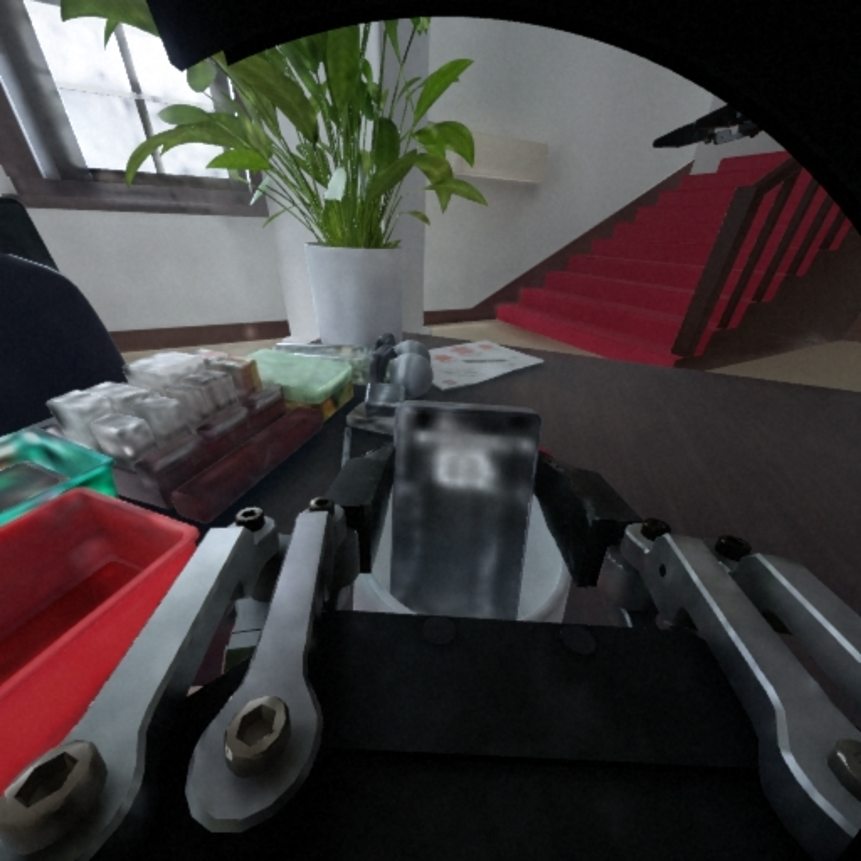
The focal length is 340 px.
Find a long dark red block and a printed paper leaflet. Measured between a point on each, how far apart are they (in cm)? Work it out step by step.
Long dark red block: pixel (263, 456), depth ≈ 28.4 cm
Printed paper leaflet: pixel (459, 372), depth ≈ 50.9 cm
Gap in the image plane ≈ 21.4 cm
Depth gap = 50.9 − 28.4 = 22.5 cm
Straight-line distance = √(gap in the image plane² + depth gap²) = √(21.4² + 22.5²) = 31.1 cm
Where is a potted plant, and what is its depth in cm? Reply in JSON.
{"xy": [369, 283], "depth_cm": 51.2}
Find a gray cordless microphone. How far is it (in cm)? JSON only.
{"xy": [367, 374], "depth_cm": 42.0}
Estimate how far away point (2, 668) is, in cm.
16.2
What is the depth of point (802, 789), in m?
0.029
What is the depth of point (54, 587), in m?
0.192
